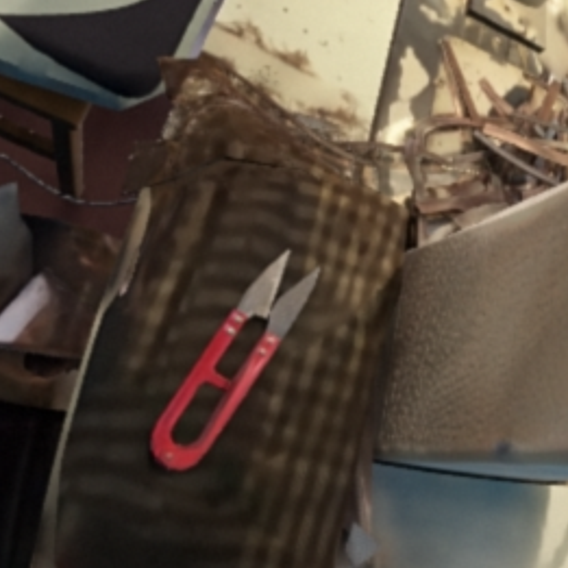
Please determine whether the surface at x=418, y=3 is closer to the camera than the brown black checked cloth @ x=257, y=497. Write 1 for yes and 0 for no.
0
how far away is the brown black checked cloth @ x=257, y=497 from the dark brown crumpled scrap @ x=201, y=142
About 18.2 cm
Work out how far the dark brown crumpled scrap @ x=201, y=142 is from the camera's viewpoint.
About 31.3 cm
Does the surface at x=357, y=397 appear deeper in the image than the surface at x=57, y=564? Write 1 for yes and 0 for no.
1
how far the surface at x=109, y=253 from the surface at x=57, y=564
About 24.8 cm
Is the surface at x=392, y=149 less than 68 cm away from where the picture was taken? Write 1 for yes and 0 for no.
1
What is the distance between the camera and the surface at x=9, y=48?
About 58.4 cm
